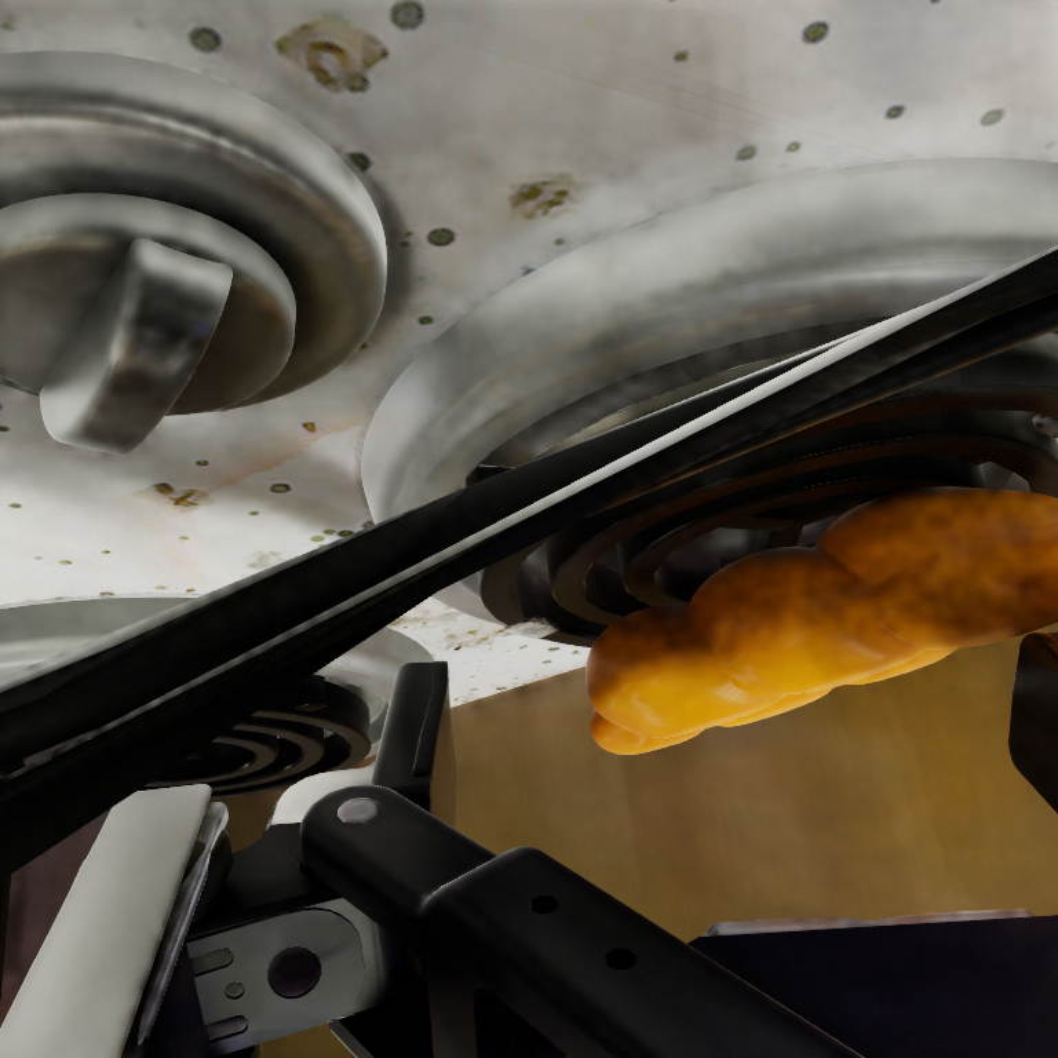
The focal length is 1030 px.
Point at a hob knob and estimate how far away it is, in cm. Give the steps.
Pixel: (70, 295)
Edge pixels: (148, 198), (148, 434)
Apparent span = 434 - 198 = 236 px
Actual span ~ 2.3 cm
Distance = focal length * actual span / apparent span = 1030 * 2.3 / 236 = 10.0 cm
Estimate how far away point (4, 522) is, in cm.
16.5
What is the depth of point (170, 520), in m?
0.171
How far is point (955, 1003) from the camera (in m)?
0.083
